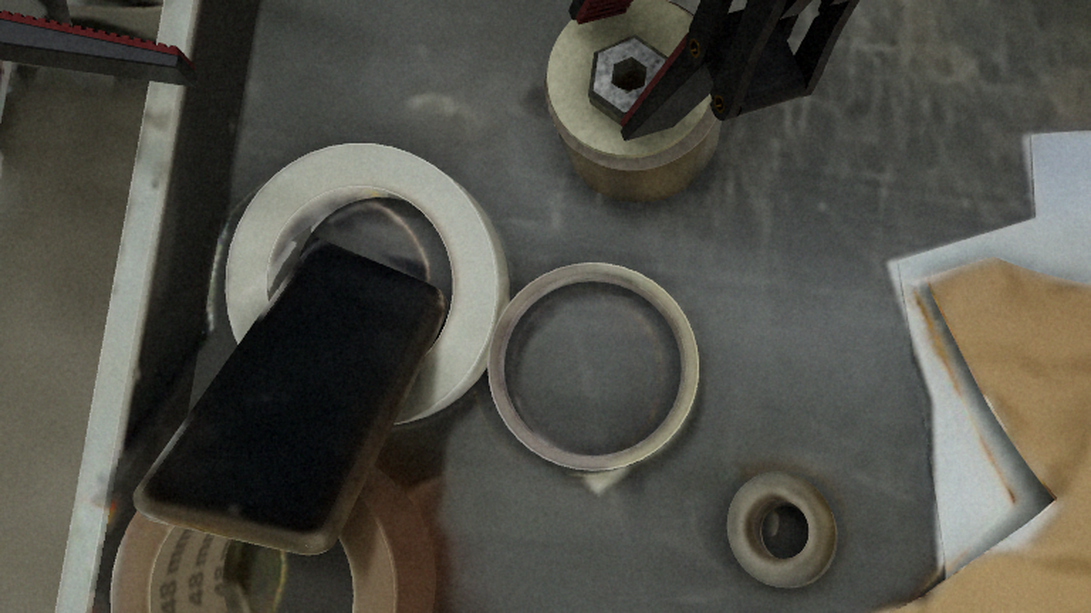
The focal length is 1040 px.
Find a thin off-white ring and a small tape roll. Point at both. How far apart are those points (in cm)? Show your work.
Thin off-white ring: pixel (496, 345), depth ≈ 46.1 cm
Small tape roll: pixel (743, 507), depth ≈ 43.1 cm
Gap across the image ≈ 12.3 cm
Depth gap = 46.1 - 43.1 = 3.0 cm
Distance = √(gap across the image² + depth gap²) = √(12.3² + 3.0²) = 12.7 cm
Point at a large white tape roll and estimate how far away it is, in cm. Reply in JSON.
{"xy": [458, 214], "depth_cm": 46.5}
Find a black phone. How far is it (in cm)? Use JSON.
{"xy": [307, 447], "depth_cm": 40.0}
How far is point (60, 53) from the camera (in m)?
0.351
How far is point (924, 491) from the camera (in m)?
0.455
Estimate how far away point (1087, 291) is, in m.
0.439
